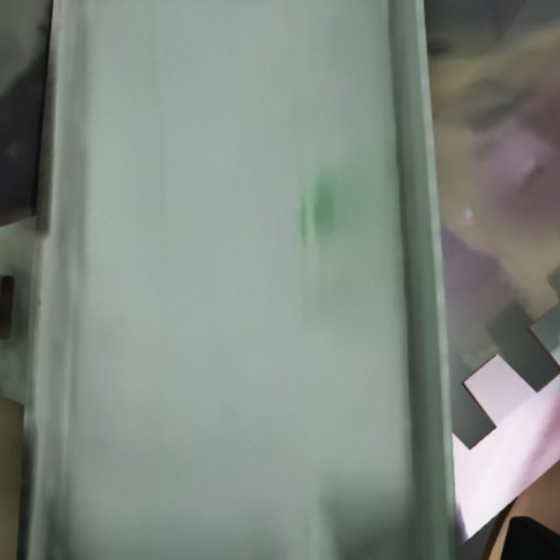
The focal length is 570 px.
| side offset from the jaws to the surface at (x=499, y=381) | right: 2.3 inches |
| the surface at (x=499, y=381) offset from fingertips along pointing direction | 1.1 inches |
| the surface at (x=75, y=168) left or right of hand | left |
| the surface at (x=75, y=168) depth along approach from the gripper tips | 1.7 inches |
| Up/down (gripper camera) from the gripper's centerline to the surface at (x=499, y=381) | up |
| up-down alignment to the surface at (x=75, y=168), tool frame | up: 2.3 inches |
